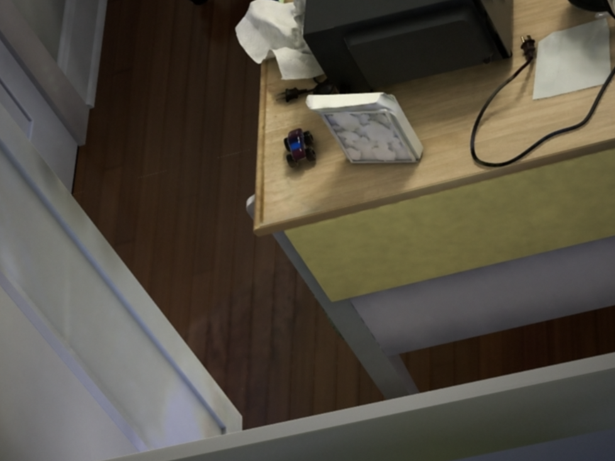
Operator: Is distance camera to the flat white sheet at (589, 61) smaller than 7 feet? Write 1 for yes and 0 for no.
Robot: 0
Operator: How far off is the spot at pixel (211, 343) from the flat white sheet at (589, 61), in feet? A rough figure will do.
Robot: 5
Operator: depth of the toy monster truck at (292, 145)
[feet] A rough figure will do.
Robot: 15
